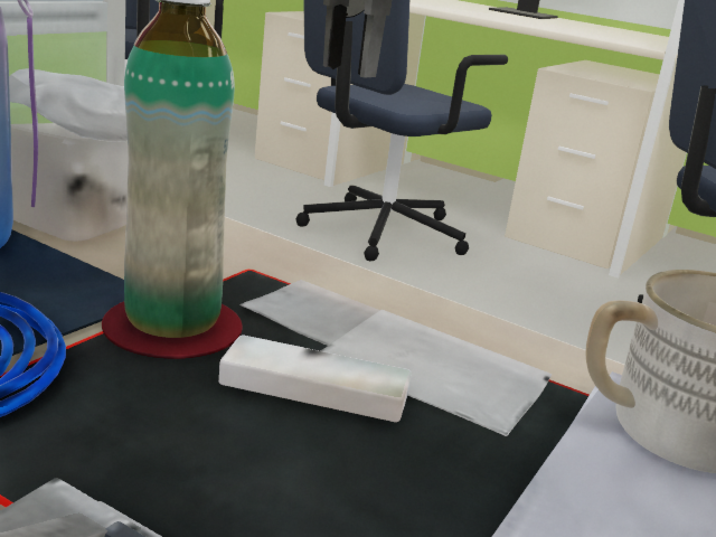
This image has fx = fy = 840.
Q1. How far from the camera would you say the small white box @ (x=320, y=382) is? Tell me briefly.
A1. 458 millimeters.

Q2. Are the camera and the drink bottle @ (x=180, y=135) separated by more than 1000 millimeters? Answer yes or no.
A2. no

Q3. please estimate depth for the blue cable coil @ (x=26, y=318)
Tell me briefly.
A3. 505 millimeters from the camera.

